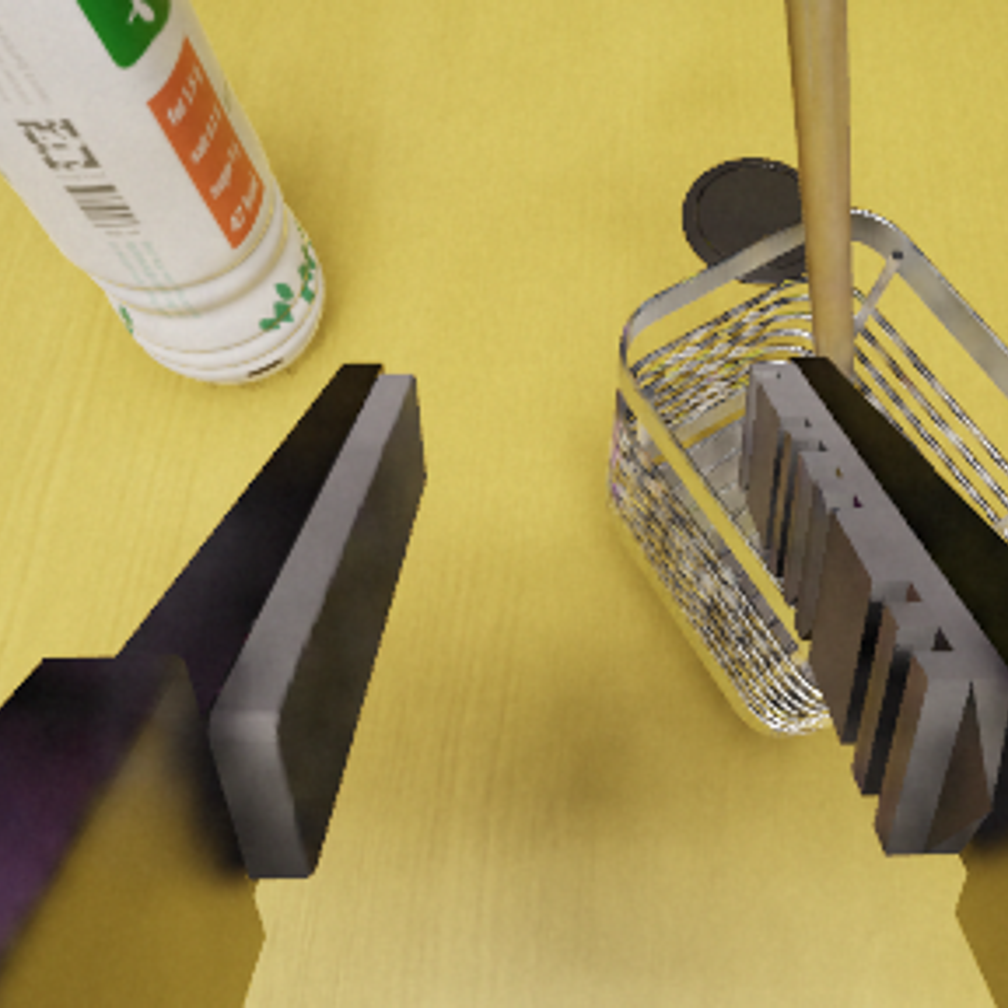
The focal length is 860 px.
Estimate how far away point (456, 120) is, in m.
0.34
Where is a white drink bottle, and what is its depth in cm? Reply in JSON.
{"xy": [215, 295], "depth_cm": 24.6}
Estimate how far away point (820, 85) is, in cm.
17.4
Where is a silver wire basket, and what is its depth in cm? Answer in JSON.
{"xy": [722, 547], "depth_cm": 26.9}
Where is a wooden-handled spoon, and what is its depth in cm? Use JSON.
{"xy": [820, 183], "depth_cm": 18.4}
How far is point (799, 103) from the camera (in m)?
0.18
